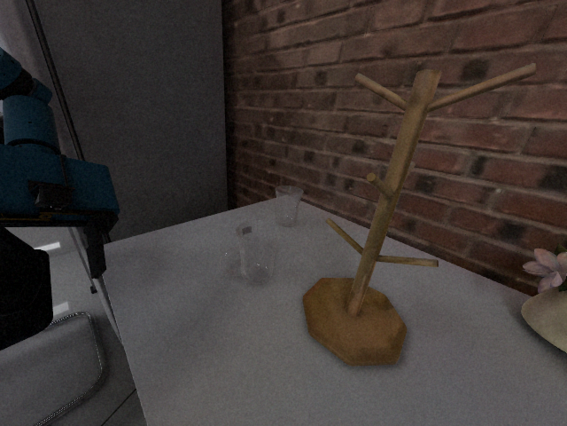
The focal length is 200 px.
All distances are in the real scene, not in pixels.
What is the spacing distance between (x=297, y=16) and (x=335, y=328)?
83.9 cm

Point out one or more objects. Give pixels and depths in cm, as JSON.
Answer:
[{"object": "clear mug", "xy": [257, 250], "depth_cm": 34.2}, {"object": "clear glass cup", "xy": [287, 215], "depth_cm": 58.0}, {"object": "wooden mug tree", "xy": [328, 310], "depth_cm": 33.7}, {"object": "pink artificial flower bouquet", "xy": [551, 264], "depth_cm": 30.9}]

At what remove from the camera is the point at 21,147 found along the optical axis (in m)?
0.252

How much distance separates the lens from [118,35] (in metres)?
0.568

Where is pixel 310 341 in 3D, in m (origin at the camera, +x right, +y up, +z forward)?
(0.039, -0.186, 0.297)

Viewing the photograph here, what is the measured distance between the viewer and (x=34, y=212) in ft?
0.757

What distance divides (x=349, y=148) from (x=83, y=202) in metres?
0.610

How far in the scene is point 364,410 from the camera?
0.756 ft

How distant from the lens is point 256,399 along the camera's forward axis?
0.231 meters

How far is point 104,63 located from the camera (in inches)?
22.32

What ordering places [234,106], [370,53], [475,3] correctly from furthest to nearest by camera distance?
1. [234,106]
2. [370,53]
3. [475,3]

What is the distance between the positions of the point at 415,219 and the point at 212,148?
0.804m

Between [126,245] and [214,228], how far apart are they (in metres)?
0.196

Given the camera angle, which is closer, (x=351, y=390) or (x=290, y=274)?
(x=351, y=390)

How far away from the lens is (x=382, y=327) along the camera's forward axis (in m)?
0.316

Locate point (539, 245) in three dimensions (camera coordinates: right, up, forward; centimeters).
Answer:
(51.2, -6.5, 41.0)

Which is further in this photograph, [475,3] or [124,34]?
[124,34]

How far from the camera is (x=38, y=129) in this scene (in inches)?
10.70
